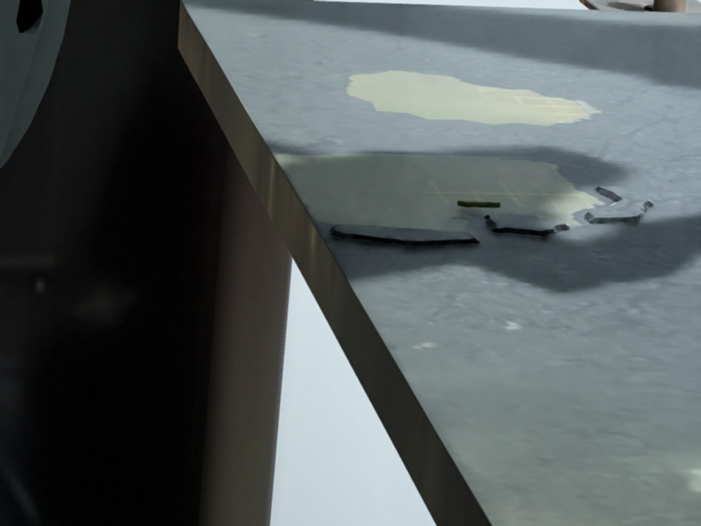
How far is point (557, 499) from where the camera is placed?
0.519 metres

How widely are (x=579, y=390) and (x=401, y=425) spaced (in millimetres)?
40

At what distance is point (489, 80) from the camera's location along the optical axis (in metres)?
0.861

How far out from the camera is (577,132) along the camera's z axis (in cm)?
80.3

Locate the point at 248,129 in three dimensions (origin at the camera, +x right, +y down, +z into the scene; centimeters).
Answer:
(-3.1, -4.0, 79.6)

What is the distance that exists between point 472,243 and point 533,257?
17 mm

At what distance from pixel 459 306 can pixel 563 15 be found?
1.172 feet

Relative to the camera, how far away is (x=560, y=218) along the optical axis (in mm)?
711

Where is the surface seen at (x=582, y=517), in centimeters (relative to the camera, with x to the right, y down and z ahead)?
(4.5, 4.9, 51.1)

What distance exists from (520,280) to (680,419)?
9.7 cm

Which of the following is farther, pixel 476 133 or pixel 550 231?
pixel 476 133

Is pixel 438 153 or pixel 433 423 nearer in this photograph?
pixel 433 423

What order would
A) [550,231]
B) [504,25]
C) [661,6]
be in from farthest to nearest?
1. [661,6]
2. [504,25]
3. [550,231]

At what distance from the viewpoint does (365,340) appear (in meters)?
0.622

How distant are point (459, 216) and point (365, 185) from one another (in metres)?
0.035

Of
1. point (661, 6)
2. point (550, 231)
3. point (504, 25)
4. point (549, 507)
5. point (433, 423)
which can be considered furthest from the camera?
point (661, 6)

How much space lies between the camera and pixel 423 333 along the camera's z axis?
0.611 metres

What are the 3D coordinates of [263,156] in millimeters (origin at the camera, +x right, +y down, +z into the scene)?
(-25, -31, 768)

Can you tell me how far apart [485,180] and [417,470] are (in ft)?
0.623

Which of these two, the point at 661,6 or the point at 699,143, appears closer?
the point at 699,143

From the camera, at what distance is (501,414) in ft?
1.846

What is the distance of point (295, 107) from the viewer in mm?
809

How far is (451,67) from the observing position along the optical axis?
0.876m
